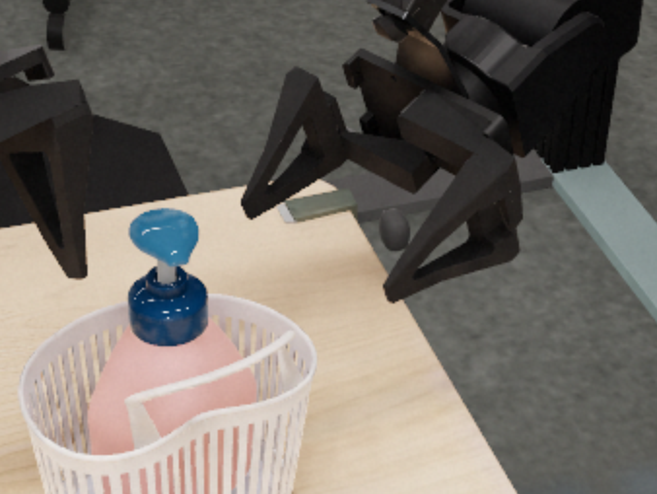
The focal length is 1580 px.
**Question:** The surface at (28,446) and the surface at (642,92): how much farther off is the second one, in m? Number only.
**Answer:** 1.47

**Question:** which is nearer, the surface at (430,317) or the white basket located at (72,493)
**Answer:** white basket located at (72,493)

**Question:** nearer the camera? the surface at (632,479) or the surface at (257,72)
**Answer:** surface at (632,479)

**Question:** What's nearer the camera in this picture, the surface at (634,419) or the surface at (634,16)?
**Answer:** surface at (634,16)

